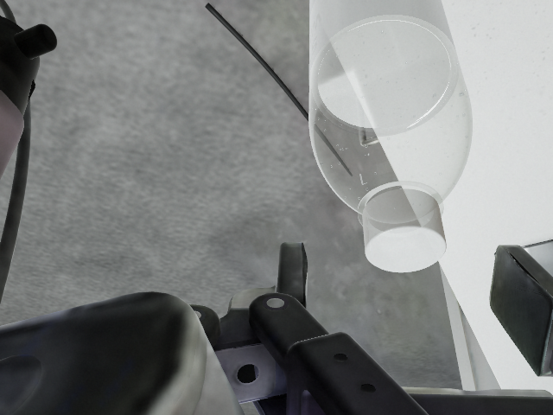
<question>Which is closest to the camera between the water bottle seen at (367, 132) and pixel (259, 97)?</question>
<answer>The water bottle seen at (367, 132) is nearer the lens.</answer>
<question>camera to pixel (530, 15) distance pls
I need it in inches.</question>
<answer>Looks like 17.4 in.</answer>
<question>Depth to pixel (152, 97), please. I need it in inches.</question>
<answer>Somewhere near 63.7 in.</answer>
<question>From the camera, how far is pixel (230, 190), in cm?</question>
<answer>192.0 cm.</answer>
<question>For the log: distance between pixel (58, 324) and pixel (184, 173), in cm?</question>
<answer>About 181.1 cm.</answer>
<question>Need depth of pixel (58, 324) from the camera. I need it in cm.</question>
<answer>It's roughly 7.9 cm from the lens.</answer>
